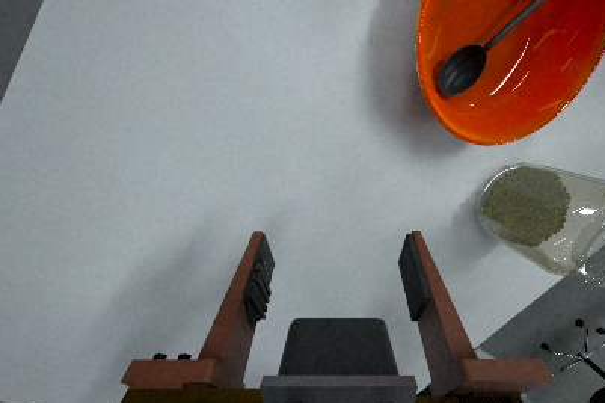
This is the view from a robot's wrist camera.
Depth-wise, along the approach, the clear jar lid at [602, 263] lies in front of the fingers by 57 mm.
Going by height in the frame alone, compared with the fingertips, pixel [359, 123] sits higher.
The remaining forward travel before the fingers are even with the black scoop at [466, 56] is 217 mm.
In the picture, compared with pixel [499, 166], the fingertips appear lower.
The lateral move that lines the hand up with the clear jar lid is 267 mm right.
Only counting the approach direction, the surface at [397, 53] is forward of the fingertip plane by 227 mm.
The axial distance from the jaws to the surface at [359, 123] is 198 mm.
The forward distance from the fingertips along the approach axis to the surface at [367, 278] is 126 mm.
